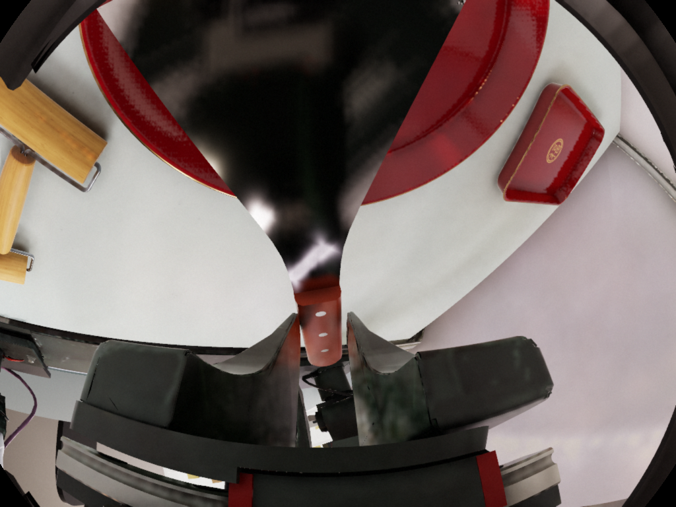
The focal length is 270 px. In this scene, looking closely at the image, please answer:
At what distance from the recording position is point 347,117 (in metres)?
0.06

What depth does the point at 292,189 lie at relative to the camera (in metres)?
0.08

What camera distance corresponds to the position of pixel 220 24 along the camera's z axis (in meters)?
0.04

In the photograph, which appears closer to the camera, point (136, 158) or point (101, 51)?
point (101, 51)

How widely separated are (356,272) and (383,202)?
104mm

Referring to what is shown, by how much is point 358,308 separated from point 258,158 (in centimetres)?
36.0

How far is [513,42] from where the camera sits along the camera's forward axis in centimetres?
14.5

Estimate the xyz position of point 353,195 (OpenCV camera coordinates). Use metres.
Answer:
(0.005, -0.018, 0.085)

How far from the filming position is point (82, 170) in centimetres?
10.1

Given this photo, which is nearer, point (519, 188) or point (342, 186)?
point (342, 186)

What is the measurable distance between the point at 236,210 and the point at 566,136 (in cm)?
43.5

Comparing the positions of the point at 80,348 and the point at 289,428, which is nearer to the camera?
the point at 289,428

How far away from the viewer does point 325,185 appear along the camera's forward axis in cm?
7.9

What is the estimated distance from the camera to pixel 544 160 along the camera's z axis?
0.969ft

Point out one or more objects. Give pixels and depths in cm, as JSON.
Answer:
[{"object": "wooden double ended dough roller", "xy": [85, 149], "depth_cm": 9.8}, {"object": "red rectangular tray", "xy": [573, 138], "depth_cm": 28.1}]

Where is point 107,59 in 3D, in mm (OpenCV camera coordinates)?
(-110, -93, 74)

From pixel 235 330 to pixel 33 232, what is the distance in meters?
0.27

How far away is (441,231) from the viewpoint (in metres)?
0.33
